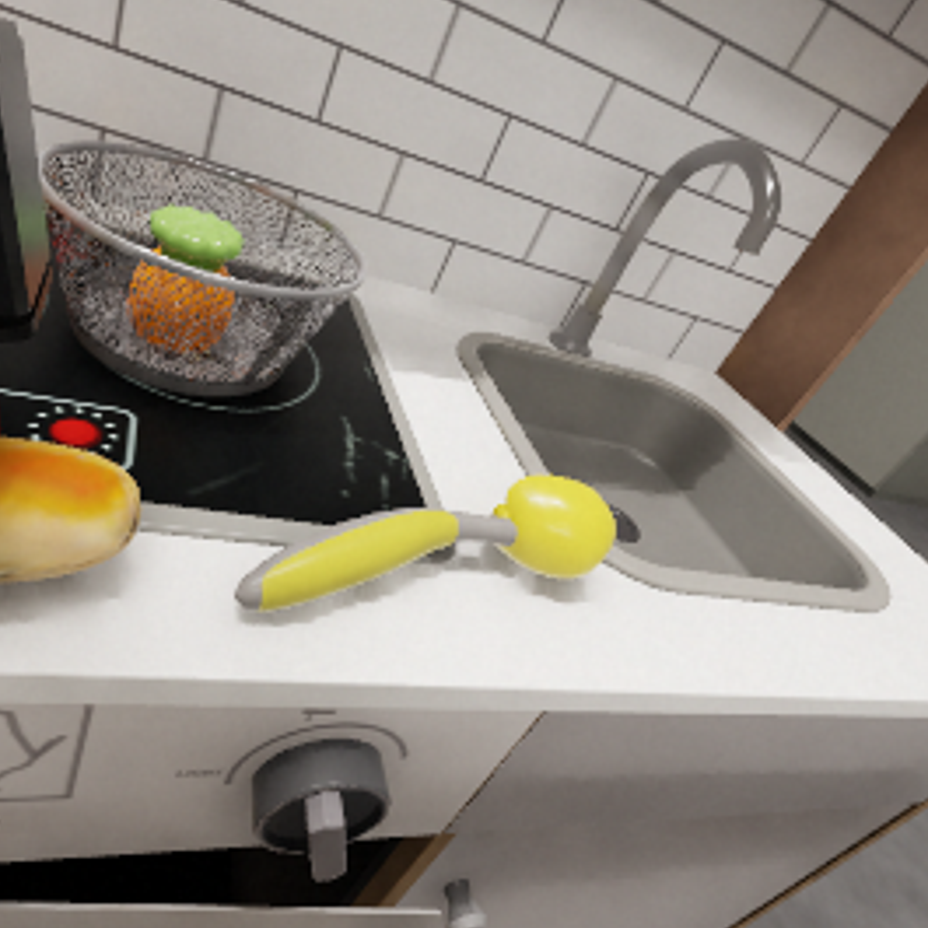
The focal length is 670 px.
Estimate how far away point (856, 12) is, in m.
0.40
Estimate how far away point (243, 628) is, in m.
0.18
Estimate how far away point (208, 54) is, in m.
0.34
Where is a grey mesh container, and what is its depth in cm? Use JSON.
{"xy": [278, 337], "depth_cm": 24.0}
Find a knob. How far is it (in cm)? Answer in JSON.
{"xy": [337, 810], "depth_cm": 18.4}
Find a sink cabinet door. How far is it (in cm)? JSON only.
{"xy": [621, 926], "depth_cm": 39.4}
